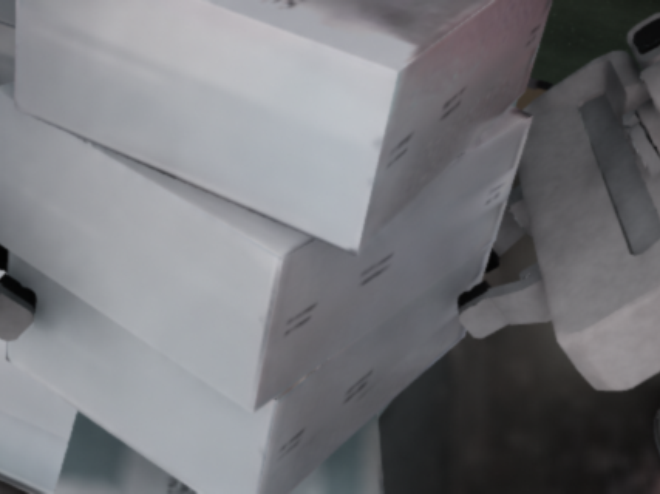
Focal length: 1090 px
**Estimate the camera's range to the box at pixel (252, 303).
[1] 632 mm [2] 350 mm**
[2]

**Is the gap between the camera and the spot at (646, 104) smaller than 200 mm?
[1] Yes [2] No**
[2]

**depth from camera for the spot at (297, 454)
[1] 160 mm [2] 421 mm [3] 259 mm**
[2]

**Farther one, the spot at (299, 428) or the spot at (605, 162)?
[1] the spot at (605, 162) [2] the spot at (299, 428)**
[1]

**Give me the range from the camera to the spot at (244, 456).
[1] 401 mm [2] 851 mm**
[1]

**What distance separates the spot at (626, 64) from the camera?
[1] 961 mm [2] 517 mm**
[2]

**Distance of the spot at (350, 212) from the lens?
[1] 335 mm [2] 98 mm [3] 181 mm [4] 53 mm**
[1]

